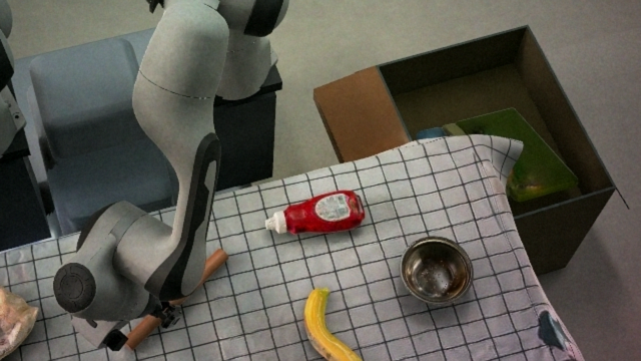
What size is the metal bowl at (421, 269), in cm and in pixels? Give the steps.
True size ~ 13.4 cm
Edge pixels: (402, 253), (470, 287)
Size in the image = sqrt((470 - 402)**2 + (287 - 253)**2) = 76 px
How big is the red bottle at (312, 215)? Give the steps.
True size ~ 14.5 cm
Edge pixels: (285, 220), (363, 207)
Size in the image = sqrt((363 - 285)**2 + (220 - 207)**2) = 79 px
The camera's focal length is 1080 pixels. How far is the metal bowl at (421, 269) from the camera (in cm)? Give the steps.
Distance = focal length * true size / size in the image = 1080 * 13.4 / 76 = 190.4 cm
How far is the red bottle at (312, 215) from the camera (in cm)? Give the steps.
Distance = focal length * true size / size in the image = 1080 * 14.5 / 79 = 198.2 cm
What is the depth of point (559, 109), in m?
2.563
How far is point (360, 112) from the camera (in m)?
2.492
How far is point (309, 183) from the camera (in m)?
2.031
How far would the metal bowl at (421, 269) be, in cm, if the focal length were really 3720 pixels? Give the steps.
Distance = focal length * true size / size in the image = 3720 * 13.4 / 76 = 655.9 cm
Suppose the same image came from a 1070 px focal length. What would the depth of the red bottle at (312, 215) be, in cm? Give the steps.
Distance = focal length * true size / size in the image = 1070 * 14.5 / 79 = 196.4 cm
